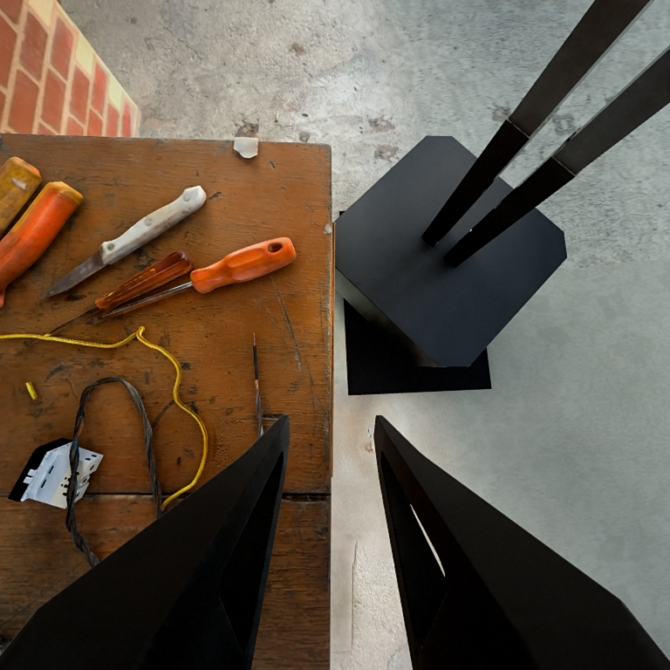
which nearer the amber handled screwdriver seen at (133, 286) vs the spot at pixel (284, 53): amber handled screwdriver seen at (133, 286)
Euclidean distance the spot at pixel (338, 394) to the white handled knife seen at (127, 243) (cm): 79
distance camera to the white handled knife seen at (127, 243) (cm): 21
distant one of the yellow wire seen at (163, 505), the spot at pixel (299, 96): spot at pixel (299, 96)
